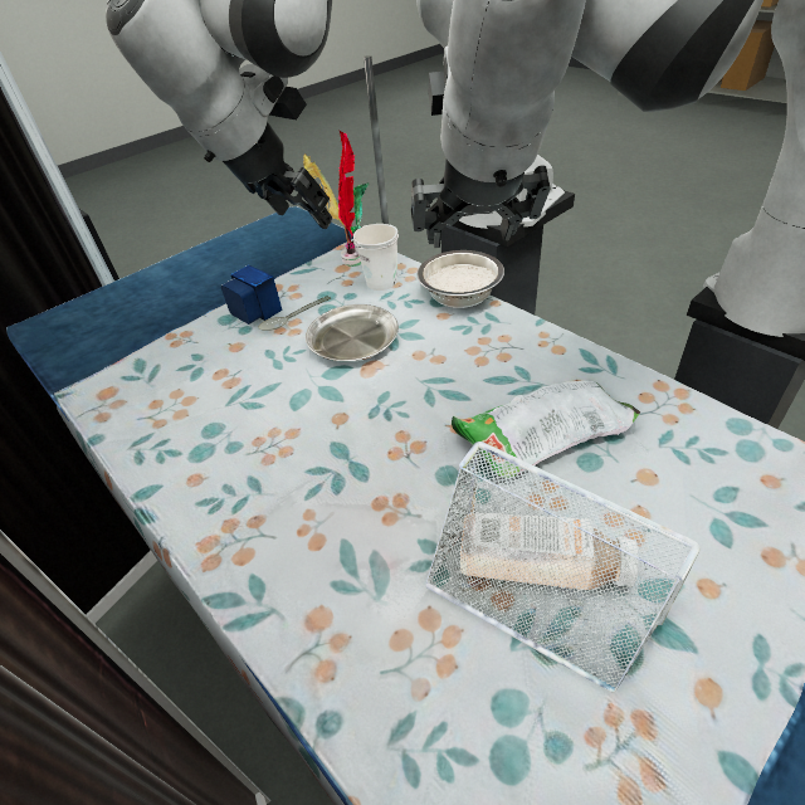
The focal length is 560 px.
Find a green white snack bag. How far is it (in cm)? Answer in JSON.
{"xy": [560, 411], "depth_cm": 65.0}
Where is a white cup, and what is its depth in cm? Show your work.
Position in the image: (381, 271)
Opposite edges: (362, 268), (397, 261)
Apparent size = √((397 − 362)² + (268 − 261)²) = 36 px
Real size ≈ 5.8 cm
Distance from the camera = focal length × real size ÷ apparent size = 560 × 5.8 ÷ 36 = 90.2 cm
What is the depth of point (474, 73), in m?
0.384
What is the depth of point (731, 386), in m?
0.811
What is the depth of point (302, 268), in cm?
100.0
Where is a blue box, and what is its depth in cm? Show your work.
Position in the image: (257, 289)
Opposite edges: (242, 268), (259, 318)
Apparent size = √((259 − 242)² + (318 − 268)²) = 53 px
Real size ≈ 8.4 cm
Distance from the camera = focal length × real size ÷ apparent size = 560 × 8.4 ÷ 53 = 88.8 cm
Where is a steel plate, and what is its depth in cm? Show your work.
Position in the image: (351, 325)
Opposite edges: (305, 333), (397, 333)
Apparent size = 397 − 305 = 92 px
Real size ≈ 13.6 cm
Distance from the camera = focal length × real size ÷ apparent size = 560 × 13.6 ÷ 92 = 82.8 cm
